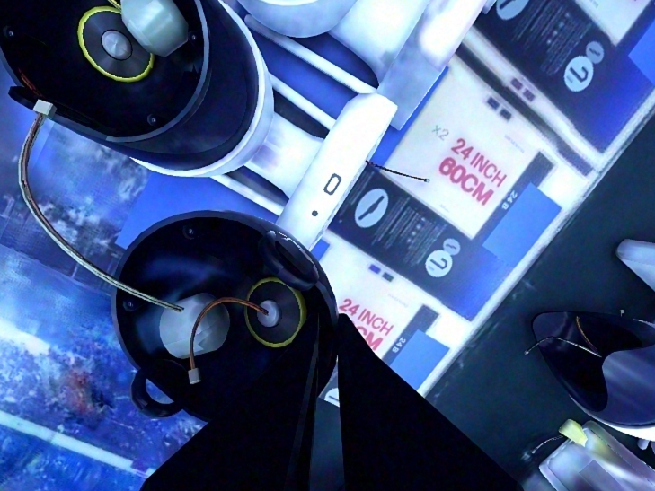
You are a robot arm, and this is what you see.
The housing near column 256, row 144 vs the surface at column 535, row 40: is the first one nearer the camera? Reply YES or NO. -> YES.
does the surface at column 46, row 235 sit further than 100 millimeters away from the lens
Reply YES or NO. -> YES.
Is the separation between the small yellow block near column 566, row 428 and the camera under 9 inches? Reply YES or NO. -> NO.
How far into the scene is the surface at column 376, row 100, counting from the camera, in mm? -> 149 millimeters.
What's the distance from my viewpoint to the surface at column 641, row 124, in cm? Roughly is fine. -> 31 centimeters.
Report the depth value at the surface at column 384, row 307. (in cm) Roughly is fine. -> 33 centimeters.
